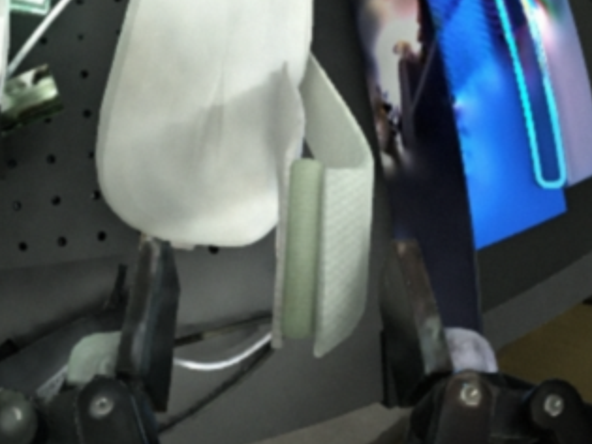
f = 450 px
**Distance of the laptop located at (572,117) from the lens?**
About 26.1 cm

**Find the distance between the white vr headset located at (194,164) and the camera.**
About 20.6 cm

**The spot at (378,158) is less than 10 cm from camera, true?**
No

